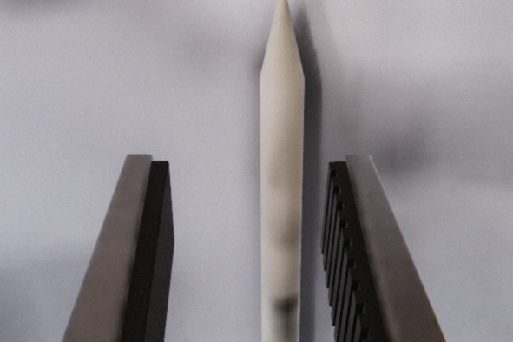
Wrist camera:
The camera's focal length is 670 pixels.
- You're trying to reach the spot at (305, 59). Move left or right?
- Right, as far as I can tell.
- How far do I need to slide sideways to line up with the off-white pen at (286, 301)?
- Should be 0.9 cm to the right.
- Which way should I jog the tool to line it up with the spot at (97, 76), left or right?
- Looks like left.
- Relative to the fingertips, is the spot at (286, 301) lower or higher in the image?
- The spot at (286, 301) is lower in the image.
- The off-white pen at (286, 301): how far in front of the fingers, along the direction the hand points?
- Still 1.1 cm.
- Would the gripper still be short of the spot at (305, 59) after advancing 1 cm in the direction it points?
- yes
